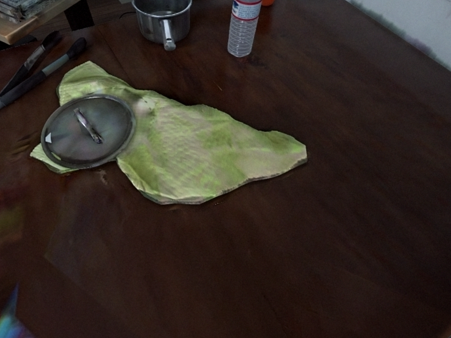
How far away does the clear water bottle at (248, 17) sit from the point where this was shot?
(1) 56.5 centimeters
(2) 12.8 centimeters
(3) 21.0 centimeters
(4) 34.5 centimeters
(1)
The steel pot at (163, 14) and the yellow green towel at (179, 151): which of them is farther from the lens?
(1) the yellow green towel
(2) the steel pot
(2)
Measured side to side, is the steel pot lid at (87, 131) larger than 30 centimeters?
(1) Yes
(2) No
(2)
